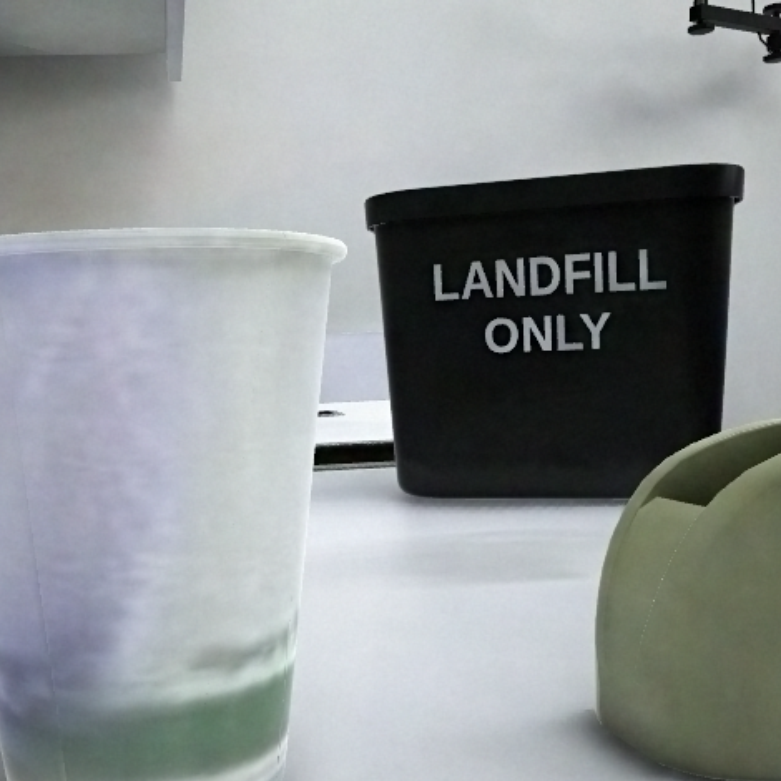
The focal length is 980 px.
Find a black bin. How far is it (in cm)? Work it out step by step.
Position in the image: (585, 294)
Edges: (385, 355), (727, 324)
Apparent size = sqrt((727 - 385)^2 + (355 - 324)^2) = 343 px
Actual size: about 17.0 cm
Distance from the camera = focal length * actual size / apparent size = 980 * 17.0 / 343 = 48.6 cm
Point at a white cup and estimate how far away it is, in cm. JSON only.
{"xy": [138, 496], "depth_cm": 16.5}
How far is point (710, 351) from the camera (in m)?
0.49
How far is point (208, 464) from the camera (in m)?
0.17
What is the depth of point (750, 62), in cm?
144.3
